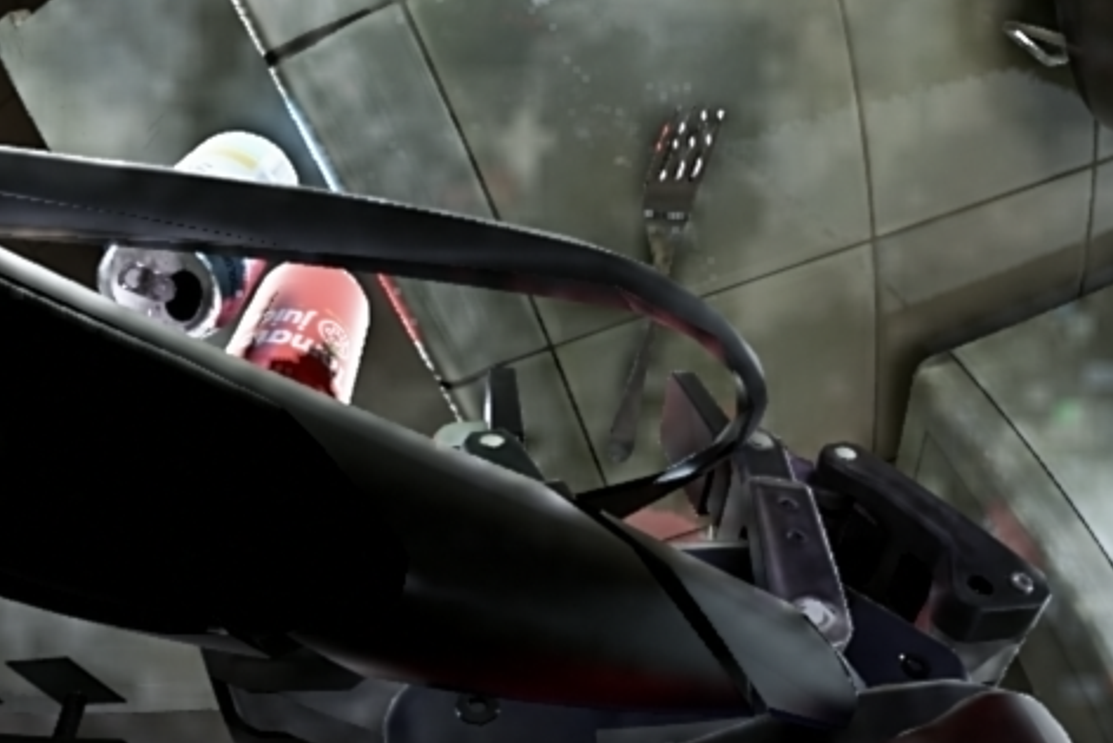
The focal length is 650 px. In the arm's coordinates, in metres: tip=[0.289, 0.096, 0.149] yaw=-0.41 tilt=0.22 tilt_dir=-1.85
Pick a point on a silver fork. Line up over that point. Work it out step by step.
Silver fork: pixel (668, 215)
Going straight down, the gripper lands at: (549, 246)
Offset right in the picture ≈ 0.046 m
Offset up in the picture ≈ 0.017 m
Picture right, in the arm's axes = (cos(yaw), sin(yaw)) = (cos(-0.41), sin(-0.41)) = (0.917, -0.399)
Picture up, in the arm's axes = (-sin(yaw), cos(yaw)) = (0.399, 0.917)
Move = offset right · picture right + offset up · picture up = 0.046 · (0.917, -0.399) + 0.017 · (0.399, 0.917) = (0.049, -0.003) m
Target = tip + move = (0.289, 0.096) + (0.049, -0.003) = (0.338, 0.093) m
Length of the move = √(0.049² + (-0.003)²) = 0.049 m
Lined up before moving (within 0.02 m)? 0.049 ≥ 0.02, so no
